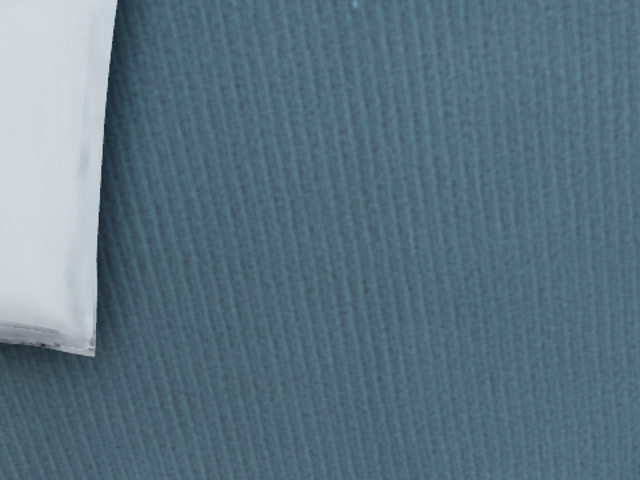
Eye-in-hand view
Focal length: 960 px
Tell me how far into the scene the point at (15, 335) sits, measured from the camera. [inches] A rough figure will do. Spell it out. Answer: Six inches
what is distance of the point at (23, 208) to the camera
[inches] A rough figure will do. Spell it out. Answer: Five inches
If I'm looking through this camera, how far away is the point at (588, 376)? [inches] A rough figure will do. Spell it out. Answer: Six inches
Checking: how far is the point at (175, 196) from my camera right now? [inches] A rough figure will do. Spell it out. Answer: Six inches
